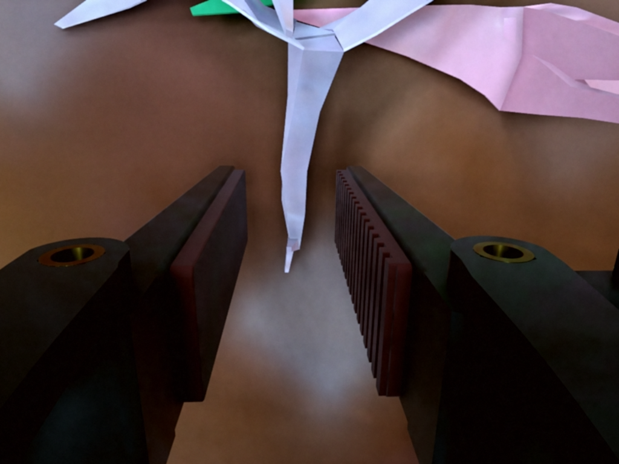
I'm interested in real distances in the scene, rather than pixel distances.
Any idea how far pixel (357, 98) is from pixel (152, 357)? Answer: They're about 10.5 centimeters apart.
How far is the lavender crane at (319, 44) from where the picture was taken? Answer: The depth is 10.5 centimeters.
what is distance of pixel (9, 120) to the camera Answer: It's about 14.2 centimeters away.
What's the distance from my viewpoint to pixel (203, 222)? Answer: About 7.4 centimeters.
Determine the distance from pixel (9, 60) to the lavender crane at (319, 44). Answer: 10.1 centimeters
